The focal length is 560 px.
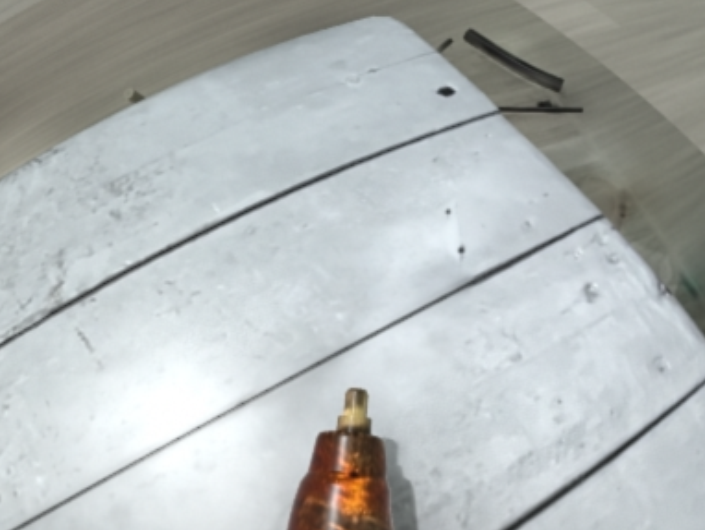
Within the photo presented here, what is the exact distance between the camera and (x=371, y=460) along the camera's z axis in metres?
0.166

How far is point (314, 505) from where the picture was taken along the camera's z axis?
157mm

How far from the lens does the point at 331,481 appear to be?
0.160m

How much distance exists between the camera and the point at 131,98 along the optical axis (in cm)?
47.9

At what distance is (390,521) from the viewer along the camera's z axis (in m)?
0.161

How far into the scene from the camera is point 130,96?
1.563ft

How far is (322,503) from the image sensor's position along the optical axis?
15.6cm

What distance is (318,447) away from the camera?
171 mm
